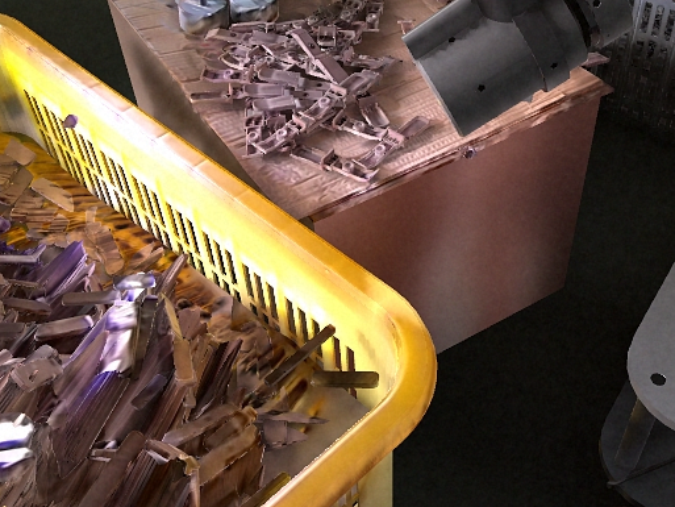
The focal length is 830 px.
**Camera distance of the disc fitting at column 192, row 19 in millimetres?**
1008

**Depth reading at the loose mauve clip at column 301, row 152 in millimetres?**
865

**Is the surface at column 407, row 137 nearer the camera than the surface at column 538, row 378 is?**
Yes.

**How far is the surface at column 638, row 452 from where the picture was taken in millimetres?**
759

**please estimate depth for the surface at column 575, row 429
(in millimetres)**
1005

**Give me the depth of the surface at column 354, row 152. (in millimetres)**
864

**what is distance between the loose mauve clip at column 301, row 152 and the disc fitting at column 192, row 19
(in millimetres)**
266

